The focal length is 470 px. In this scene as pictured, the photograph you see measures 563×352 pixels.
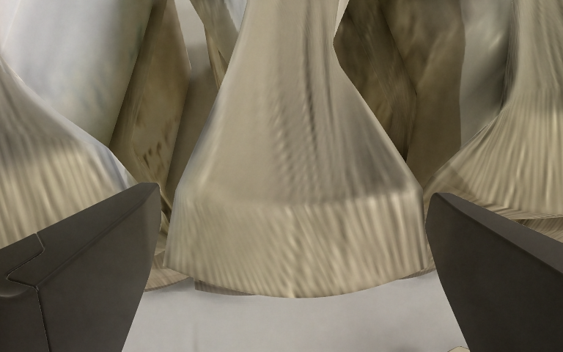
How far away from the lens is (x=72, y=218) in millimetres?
83

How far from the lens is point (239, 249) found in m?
0.15

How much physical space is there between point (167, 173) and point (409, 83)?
0.618ft

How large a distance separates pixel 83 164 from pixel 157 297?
21.2 cm

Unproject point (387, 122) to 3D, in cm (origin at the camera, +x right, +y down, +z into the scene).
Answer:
(6.3, -3.2, 28.1)

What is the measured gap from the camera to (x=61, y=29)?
18.2 centimetres

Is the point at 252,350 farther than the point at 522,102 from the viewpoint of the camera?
Yes

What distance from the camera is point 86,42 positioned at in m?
0.20

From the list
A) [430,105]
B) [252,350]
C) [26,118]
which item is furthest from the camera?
[252,350]

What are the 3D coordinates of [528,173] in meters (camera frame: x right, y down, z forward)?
(0.086, -0.001, 0.165)

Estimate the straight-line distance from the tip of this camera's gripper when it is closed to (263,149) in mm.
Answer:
40

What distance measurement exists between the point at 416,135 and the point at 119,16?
0.16 meters

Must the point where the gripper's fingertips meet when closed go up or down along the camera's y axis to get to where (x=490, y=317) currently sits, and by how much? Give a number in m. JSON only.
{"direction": "down", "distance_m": 0.018}

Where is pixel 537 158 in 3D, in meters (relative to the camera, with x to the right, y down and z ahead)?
(0.089, -0.006, 0.164)

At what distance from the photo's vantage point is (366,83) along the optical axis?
0.29 m

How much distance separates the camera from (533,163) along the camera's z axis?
6.47 inches

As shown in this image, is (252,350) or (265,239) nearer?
(265,239)

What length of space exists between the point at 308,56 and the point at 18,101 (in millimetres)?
93

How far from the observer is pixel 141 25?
0.26 meters

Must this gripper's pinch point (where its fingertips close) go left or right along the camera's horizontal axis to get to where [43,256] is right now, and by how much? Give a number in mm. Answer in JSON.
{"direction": "left", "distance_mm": 38}

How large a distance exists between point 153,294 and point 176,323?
2.6cm

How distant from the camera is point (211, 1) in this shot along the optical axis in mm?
233

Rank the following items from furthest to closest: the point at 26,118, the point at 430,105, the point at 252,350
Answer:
1. the point at 252,350
2. the point at 430,105
3. the point at 26,118

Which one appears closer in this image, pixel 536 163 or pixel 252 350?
pixel 536 163

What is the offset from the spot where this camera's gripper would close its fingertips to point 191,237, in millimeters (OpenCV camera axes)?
(-32, 12, 34)

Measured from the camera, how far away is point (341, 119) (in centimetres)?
15.3

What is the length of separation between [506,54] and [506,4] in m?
0.03
